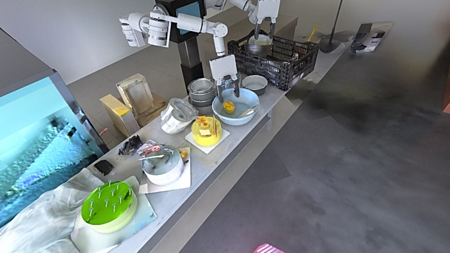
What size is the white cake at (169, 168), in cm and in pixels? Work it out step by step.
Real size ≈ 24.4 cm
Opposite edges: (142, 168), (189, 168)
Size in the image = 189 - 142 = 47 px
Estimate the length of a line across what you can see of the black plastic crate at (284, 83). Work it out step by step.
Real size ≈ 72.9 cm
Opposite edges: (227, 50), (313, 70)
Size in the image = √((313 - 227)² + (70 - 50)²) = 88 px
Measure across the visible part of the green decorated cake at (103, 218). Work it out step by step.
Real size ≈ 26.4 cm
Opposite edges: (87, 196), (120, 243)
Size in the image = √((120 - 87)² + (243 - 196)²) = 57 px
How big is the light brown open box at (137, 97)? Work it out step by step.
Real size ≈ 38.4 cm
Opposite edges: (128, 77), (146, 114)
Size in the image = √((146 - 128)² + (114 - 77)²) = 41 px
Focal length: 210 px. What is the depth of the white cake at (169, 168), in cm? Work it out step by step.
Depth = focal length × real size / size in the image = 210 × 24.4 / 47 = 109.0 cm
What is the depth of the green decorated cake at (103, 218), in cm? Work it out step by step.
Depth = focal length × real size / size in the image = 210 × 26.4 / 57 = 97.3 cm
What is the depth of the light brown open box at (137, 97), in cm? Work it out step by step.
Depth = focal length × real size / size in the image = 210 × 38.4 / 41 = 196.7 cm
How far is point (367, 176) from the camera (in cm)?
174.4
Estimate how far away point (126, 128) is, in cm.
195.5
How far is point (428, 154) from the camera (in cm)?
184.3
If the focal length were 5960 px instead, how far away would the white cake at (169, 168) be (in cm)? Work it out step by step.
Depth = focal length × real size / size in the image = 5960 × 24.4 / 47 = 3094.1 cm
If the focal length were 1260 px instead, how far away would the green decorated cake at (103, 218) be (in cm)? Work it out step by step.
Depth = focal length × real size / size in the image = 1260 × 26.4 / 57 = 583.6 cm
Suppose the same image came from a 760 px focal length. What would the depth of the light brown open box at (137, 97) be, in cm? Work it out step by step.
Depth = focal length × real size / size in the image = 760 × 38.4 / 41 = 711.8 cm
